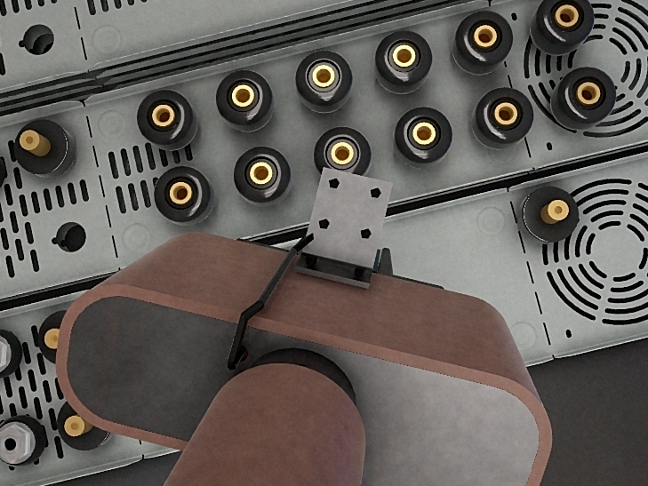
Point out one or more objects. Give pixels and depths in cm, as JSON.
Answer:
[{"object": "grey chassis", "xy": [468, 234], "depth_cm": 44.8}, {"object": "black cylinder", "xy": [507, 119], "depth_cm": 41.5}]

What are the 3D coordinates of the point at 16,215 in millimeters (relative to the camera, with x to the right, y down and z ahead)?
(-181, -16, 444)

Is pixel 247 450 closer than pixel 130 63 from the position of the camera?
Yes

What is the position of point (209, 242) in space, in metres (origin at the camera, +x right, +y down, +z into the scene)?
(-0.043, 0.000, 0.284)

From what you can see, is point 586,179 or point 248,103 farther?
point 586,179

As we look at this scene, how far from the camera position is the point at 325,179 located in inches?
11.32

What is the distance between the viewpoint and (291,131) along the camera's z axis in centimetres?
44.4

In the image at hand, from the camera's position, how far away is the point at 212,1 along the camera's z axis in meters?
0.427

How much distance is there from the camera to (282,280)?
0.257m

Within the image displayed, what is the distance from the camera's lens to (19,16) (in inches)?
16.91

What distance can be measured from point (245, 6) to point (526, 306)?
0.234 meters

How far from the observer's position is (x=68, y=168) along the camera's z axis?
44.6cm

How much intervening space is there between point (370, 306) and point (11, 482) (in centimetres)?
30.1

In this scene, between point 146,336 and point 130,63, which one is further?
point 130,63

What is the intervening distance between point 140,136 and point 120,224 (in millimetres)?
53

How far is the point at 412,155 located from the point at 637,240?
147 mm

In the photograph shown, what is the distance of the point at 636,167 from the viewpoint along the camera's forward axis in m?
0.450

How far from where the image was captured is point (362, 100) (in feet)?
1.460
